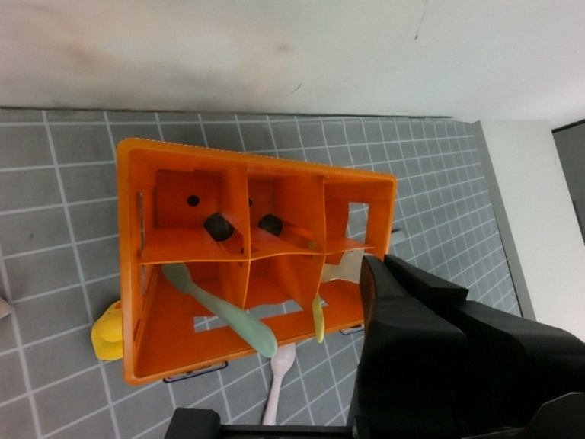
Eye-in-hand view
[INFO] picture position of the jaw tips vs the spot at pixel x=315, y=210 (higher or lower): lower
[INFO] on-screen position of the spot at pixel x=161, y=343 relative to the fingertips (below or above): below
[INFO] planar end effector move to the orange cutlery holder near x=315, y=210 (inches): 1 left, then 0 up
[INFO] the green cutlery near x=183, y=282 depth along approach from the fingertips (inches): 3
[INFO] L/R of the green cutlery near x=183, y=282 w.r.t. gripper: left
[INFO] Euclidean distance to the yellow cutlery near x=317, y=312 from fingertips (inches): 3
